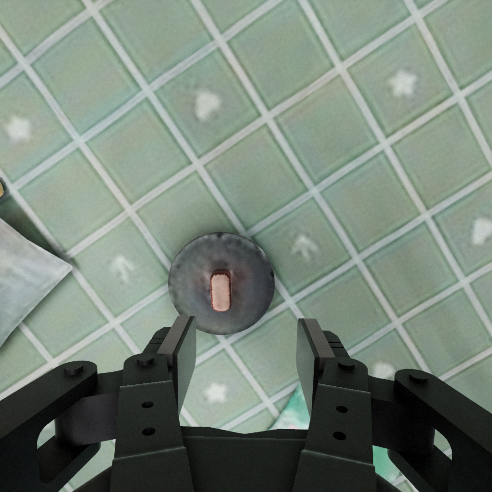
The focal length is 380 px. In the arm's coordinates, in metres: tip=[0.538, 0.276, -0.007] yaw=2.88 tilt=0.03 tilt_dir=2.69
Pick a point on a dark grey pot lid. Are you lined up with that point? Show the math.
Dark grey pot lid: pixel (215, 289)
Going straight down, the gripper lands at: (244, 293)
Offset right in the image ≈ -0.016 m
Offset up in the image ≈ 0.006 m
Image right, in the arm's axes = (cos(yaw), sin(yaw)) = (cos(2.88), sin(2.88)) = (-0.966, 0.259)
Image up, in the arm's axes = (-sin(yaw), cos(yaw)) = (-0.259, -0.966)
Move = offset right · image right + offset up · image up = -0.016 · (-0.966, 0.259) + 0.006 · (-0.259, -0.966) = (0.014, -0.010) m
Goal = tip + move = (0.538, 0.276) + (0.014, -0.010) = (0.552, 0.266) m
Length of the move = √(0.014² + (-0.010)²) = 0.017 m
Lined up (within 0.02 m)? 0.017 < 0.02, so yes
